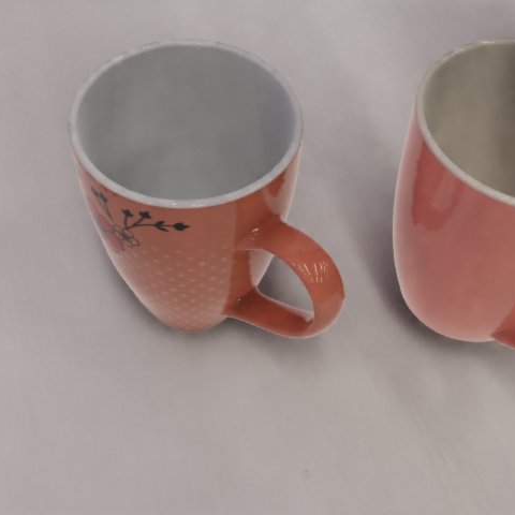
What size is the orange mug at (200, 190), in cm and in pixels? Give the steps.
Physical span ≈ 11.3 cm
Edge pixels: (165, 39), (230, 317)
Apparent span = √((230 - 165)² + (317 - 39)²) = 285 px
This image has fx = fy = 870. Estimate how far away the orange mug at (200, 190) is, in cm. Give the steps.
Distance = focal length · physical span / apparent span = 870 · 11.3 / 285 = 34.5 cm
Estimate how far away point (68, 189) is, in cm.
41.4
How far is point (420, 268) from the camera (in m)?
0.326
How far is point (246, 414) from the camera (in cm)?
35.4
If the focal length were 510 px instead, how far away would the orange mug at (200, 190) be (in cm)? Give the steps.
Distance = focal length · physical span / apparent span = 510 · 11.3 / 285 = 20.2 cm
